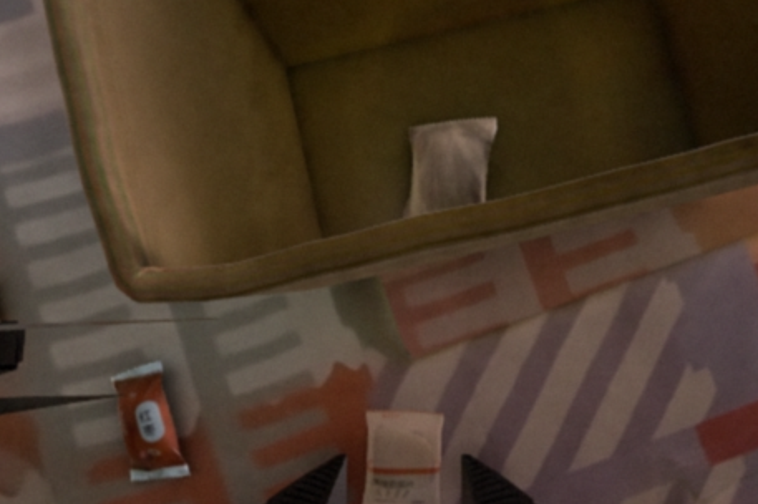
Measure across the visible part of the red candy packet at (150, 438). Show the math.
Actual span ≈ 6.3 cm
Edges: (132, 369), (161, 478)
Span in the image = √((161 − 132)² + (478 − 369)²) = 113 px
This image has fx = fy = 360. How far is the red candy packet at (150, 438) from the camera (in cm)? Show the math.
Depth = focal length × actual span ÷ span in the image = 360 × 6.3 ÷ 113 = 20.1 cm
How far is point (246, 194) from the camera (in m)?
0.122
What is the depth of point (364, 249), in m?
0.062
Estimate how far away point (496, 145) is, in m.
0.214
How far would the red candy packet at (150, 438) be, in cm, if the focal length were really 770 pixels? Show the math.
Depth = focal length × actual span ÷ span in the image = 770 × 6.3 ÷ 113 = 42.9 cm
